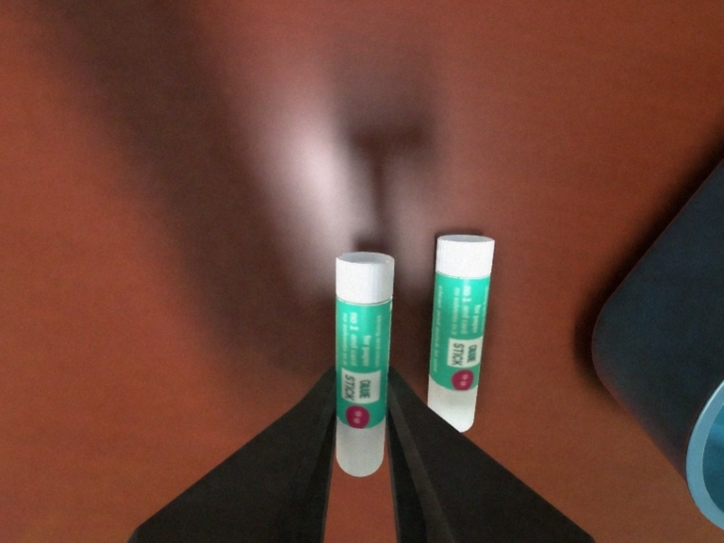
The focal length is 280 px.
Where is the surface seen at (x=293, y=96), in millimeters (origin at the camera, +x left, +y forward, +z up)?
(28, 118, 72)

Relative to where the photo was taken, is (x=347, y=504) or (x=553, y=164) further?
(x=347, y=504)

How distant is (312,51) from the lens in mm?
113

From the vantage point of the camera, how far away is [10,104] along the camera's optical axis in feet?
0.391

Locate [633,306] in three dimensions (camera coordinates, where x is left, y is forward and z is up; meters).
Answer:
(-0.115, 0.120, -0.015)

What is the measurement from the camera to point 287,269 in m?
0.137

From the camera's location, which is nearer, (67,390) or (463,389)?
(463,389)

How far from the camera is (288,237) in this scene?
133mm

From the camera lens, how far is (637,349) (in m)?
0.112

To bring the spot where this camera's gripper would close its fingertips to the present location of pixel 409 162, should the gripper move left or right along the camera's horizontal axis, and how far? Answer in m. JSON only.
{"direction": "right", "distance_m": 0.021}

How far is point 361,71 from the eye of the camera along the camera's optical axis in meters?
0.115

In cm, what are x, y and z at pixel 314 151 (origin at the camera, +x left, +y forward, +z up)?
(2.1, 12.3, 5.2)

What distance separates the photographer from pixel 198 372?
0.504 feet

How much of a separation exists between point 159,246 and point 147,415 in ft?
0.330

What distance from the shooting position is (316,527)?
0.077 m

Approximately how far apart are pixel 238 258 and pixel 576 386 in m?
0.189

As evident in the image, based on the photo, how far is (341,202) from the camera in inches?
5.07

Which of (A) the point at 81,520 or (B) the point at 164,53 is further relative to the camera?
(A) the point at 81,520

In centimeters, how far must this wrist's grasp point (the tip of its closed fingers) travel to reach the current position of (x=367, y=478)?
10.3

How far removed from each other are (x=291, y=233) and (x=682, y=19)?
0.580 ft

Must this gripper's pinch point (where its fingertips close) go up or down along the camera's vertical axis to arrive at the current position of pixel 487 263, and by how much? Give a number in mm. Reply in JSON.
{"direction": "up", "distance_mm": 45}

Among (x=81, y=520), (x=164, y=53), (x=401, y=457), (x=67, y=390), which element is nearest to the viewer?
(x=401, y=457)

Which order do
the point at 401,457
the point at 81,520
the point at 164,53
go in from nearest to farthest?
the point at 401,457 → the point at 164,53 → the point at 81,520

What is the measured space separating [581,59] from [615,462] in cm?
21.4

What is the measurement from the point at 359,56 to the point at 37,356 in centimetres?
22.0

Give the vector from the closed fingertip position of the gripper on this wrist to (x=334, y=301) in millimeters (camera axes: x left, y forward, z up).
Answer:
(14, 30, 27)

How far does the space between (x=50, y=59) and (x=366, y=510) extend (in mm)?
277
